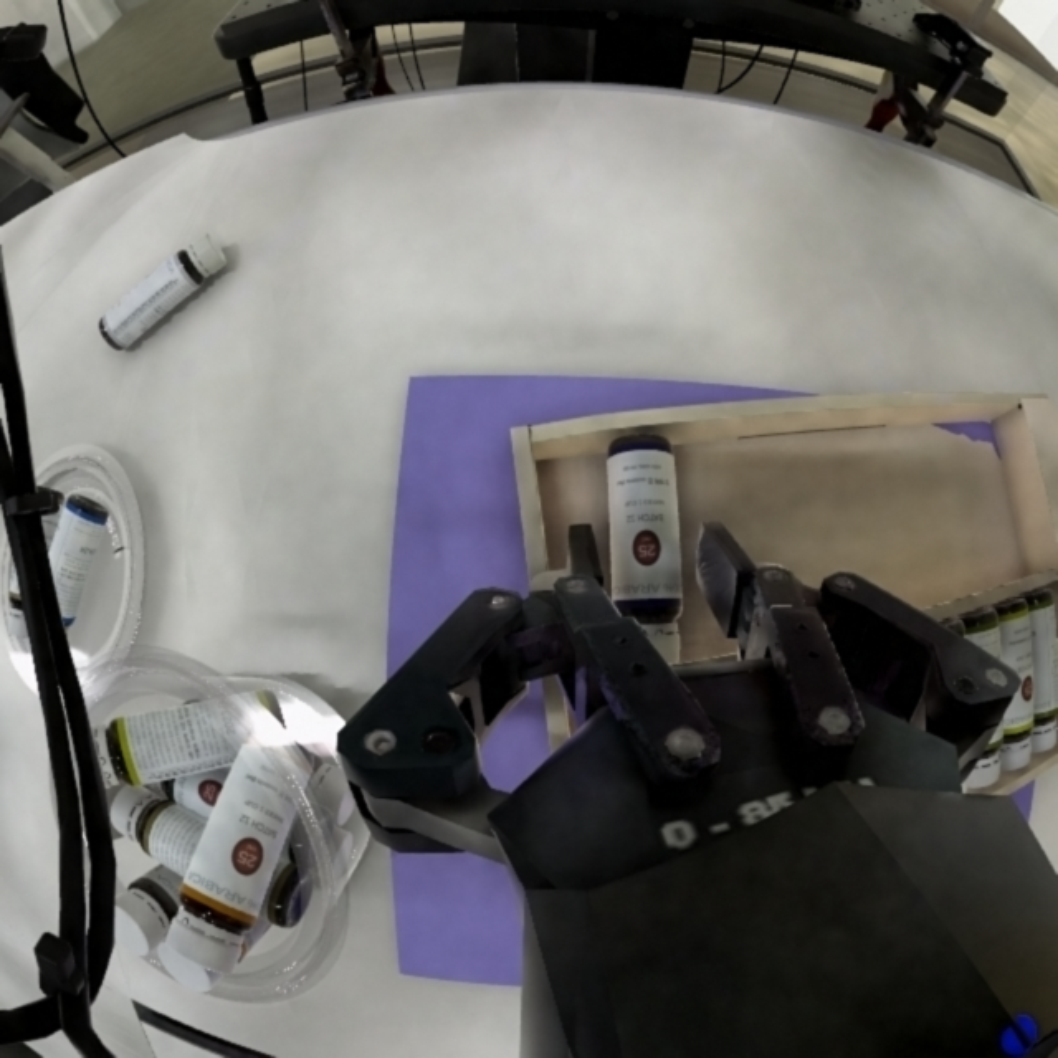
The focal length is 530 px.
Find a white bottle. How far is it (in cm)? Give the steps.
Location: (632, 480)
Edges: (641, 433), (648, 624)
Size in the image = sqrt((648 - 641)^2 + (624 - 433)^2) = 191 px
Actual size ≈ 6.4 cm
Distance from the camera = focal length * actual size / size in the image = 530 * 6.4 / 191 = 17.8 cm
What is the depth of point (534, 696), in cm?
18.6
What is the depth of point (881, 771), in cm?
6.7
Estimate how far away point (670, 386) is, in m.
0.205
